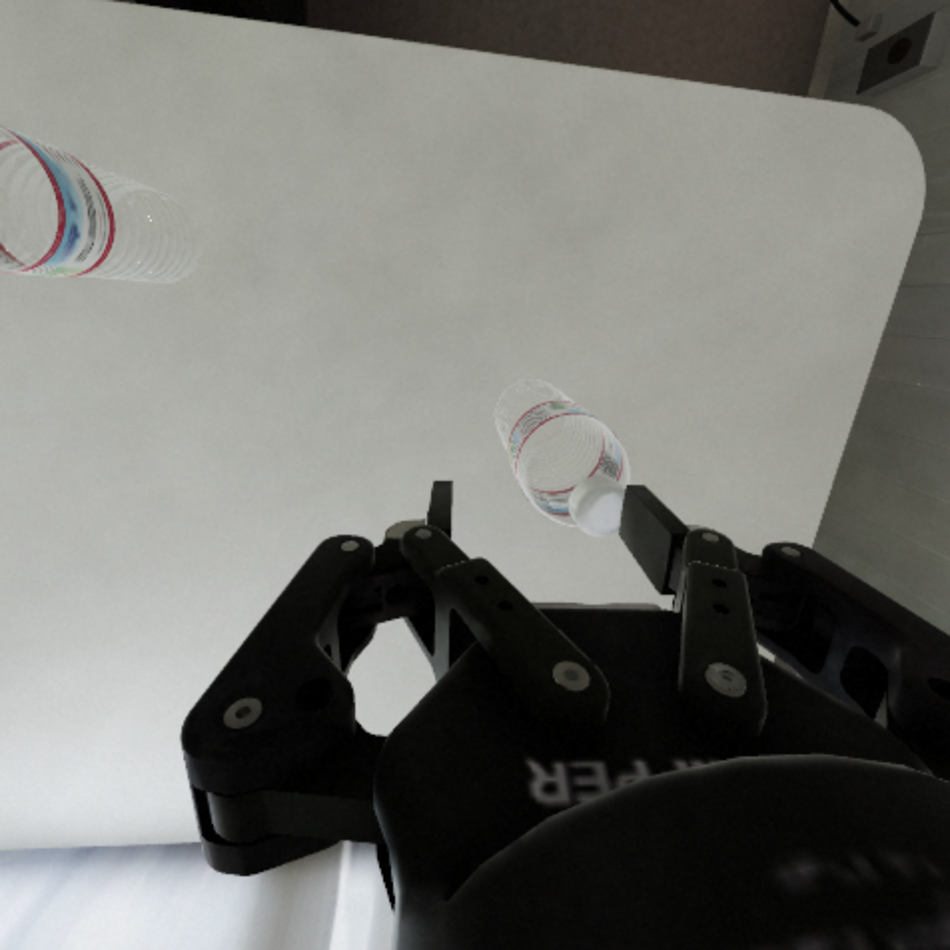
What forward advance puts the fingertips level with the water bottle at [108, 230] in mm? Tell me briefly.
110 mm from the fingertips.
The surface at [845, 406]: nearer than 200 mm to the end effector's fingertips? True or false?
False
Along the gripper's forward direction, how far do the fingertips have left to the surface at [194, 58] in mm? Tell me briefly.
Looks like 215 mm.
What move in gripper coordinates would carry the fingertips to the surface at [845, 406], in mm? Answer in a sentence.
The gripper should go 333 mm to the right, 22 mm down and 235 mm forward.
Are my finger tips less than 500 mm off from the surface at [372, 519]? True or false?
True
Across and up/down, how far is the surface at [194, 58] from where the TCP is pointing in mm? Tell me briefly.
Go 204 mm to the left and 228 mm up.
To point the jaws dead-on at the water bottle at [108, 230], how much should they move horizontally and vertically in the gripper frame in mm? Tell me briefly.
Shift 213 mm to the left and 108 mm up.
